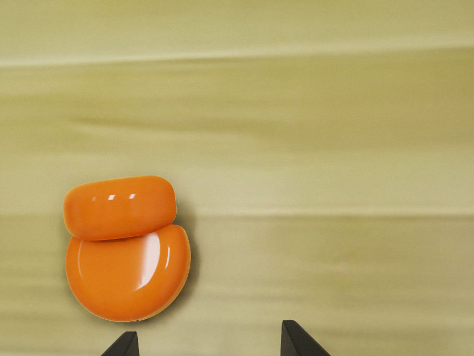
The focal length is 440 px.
L/R of the orange charging case located at <115, 222> w.r.t. gripper = left
fingertip-to-point <290, 167> lateral offset (cm; count right as positive) = 3.6
the orange charging case located at <115, 222> depth along approach from the jaw tips (cm) = 5.7
